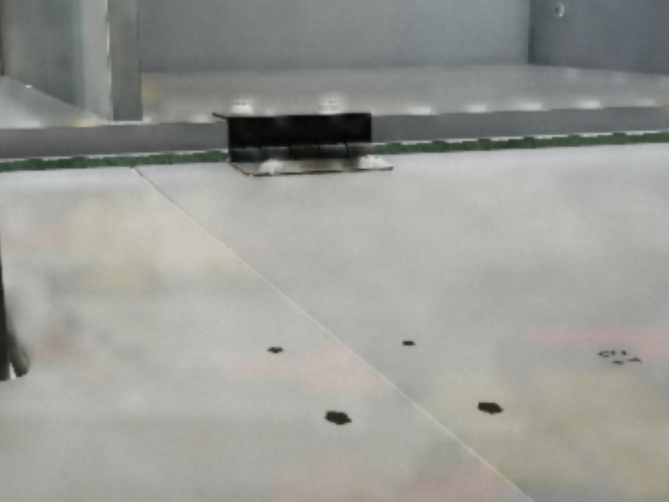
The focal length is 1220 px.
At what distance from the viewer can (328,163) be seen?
363mm

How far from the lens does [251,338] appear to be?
0.21 metres

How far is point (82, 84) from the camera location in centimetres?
39.0

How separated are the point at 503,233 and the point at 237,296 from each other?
0.08 metres

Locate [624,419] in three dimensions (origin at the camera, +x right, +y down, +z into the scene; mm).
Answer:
(43, 25, 180)

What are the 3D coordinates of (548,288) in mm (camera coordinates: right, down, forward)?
(43, 8, 246)

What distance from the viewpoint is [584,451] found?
168 millimetres

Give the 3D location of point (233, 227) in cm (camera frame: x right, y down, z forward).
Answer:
(-2.4, -0.5, 28.9)

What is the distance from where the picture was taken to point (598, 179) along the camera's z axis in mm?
356

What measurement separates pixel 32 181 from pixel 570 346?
0.18m

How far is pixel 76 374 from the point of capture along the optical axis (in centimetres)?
18.8

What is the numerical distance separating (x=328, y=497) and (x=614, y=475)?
0.04 m

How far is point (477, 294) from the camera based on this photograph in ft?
0.79

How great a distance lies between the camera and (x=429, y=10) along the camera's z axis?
0.68 metres

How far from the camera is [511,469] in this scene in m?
0.16

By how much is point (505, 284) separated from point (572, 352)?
0.04 meters
